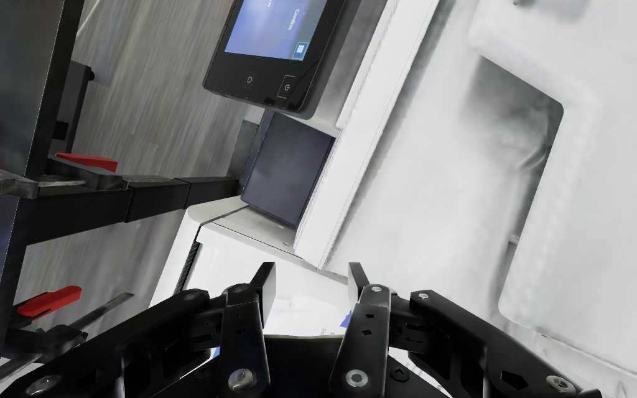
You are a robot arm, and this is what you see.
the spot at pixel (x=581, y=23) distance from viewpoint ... 16.3cm
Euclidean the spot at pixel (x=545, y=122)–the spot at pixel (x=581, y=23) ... 11.2cm
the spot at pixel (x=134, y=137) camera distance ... 125.0cm
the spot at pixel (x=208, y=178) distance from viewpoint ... 93.3cm
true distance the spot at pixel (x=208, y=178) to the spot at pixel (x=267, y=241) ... 69.5cm
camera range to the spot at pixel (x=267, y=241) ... 33.4cm
